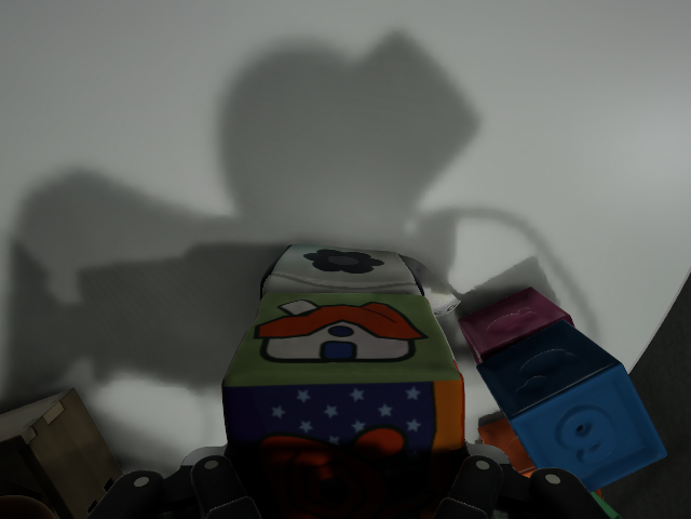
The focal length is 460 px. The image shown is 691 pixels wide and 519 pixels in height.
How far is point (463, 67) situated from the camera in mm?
268

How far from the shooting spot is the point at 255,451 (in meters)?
0.15

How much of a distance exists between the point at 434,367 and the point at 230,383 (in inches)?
2.55

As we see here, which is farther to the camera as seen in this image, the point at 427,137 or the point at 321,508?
the point at 427,137

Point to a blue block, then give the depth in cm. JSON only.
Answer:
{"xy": [609, 427], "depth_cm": 20.5}

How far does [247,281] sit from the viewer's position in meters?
0.30

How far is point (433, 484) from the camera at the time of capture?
14.8cm

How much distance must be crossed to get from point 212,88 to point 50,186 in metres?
0.12

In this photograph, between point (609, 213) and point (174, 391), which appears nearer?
point (609, 213)

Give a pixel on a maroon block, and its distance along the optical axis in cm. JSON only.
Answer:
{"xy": [534, 314], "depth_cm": 27.0}

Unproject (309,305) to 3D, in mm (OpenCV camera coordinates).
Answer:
(-15, 19, 192)

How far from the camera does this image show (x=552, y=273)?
0.977 feet

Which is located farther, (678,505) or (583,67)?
(678,505)

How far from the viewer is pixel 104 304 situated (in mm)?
303

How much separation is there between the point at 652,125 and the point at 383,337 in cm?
23.3

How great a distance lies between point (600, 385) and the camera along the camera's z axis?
0.20 m

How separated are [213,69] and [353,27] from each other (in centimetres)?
8.5

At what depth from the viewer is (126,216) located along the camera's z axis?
289mm

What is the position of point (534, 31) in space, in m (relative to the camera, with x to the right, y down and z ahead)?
(0.110, -0.131, 0.263)
